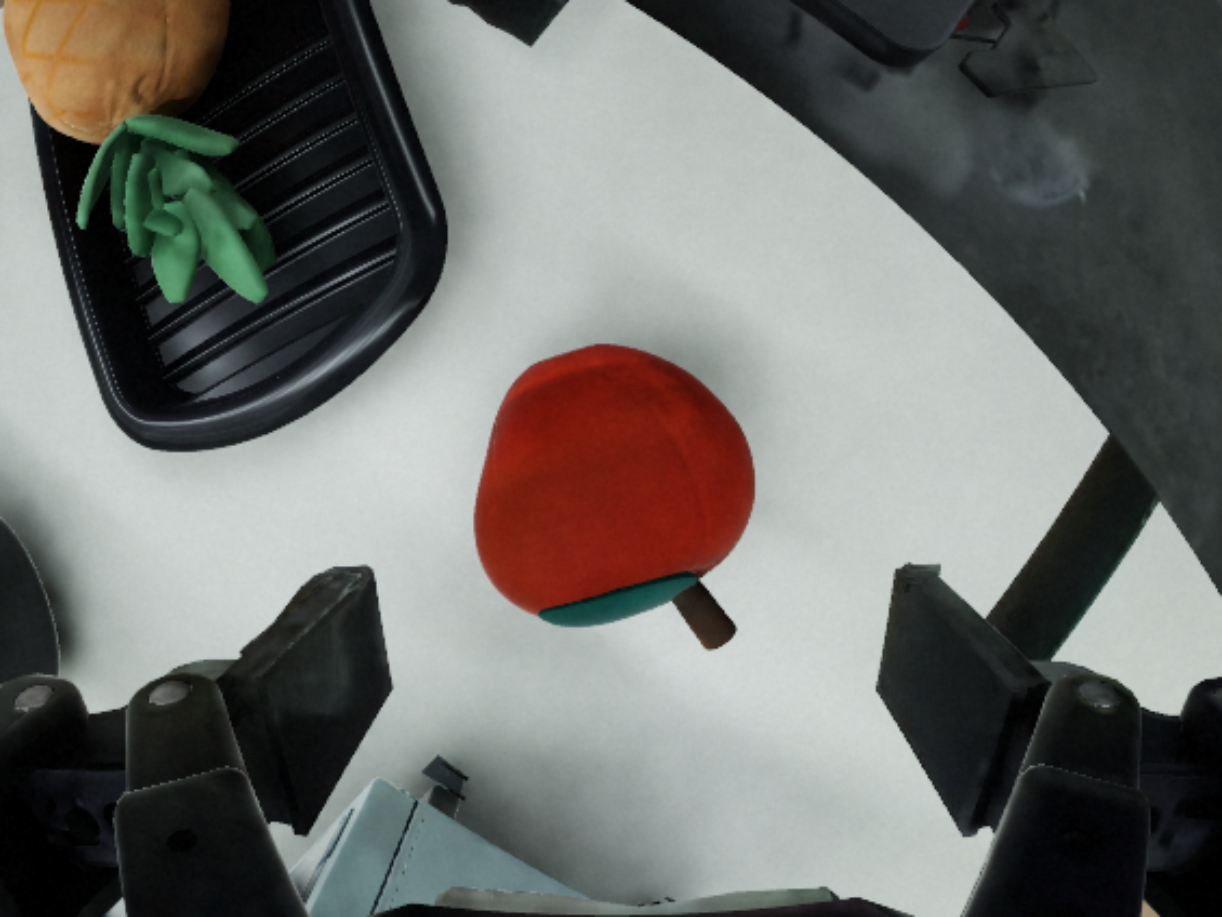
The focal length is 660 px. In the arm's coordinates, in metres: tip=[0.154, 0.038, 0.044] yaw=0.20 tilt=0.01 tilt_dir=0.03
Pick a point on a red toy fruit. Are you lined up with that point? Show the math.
Red toy fruit: pixel (615, 498)
Spot straight below the gripper: (630, 529)
Offset right in the image ≈ -0.004 m
Offset up in the image ≈ 0.008 m
Image right, in the arm's axes = (cos(yaw), sin(yaw)) = (cos(0.20), sin(0.20)) = (0.980, 0.199)
Image up, in the arm's axes = (-sin(yaw), cos(yaw)) = (-0.199, 0.980)
Move = offset right · image right + offset up · image up = -0.004 · (0.980, 0.199) + 0.008 · (-0.199, 0.980) = (-0.006, 0.007) m
Goal = tip + move = (0.154, 0.038) + (-0.006, 0.007) = (0.148, 0.045) m
Distance to move = √((-0.006)² + 0.007²) = 0.009 m
Lined up (within 0.02 m)? 0.009 < 0.02, so yes
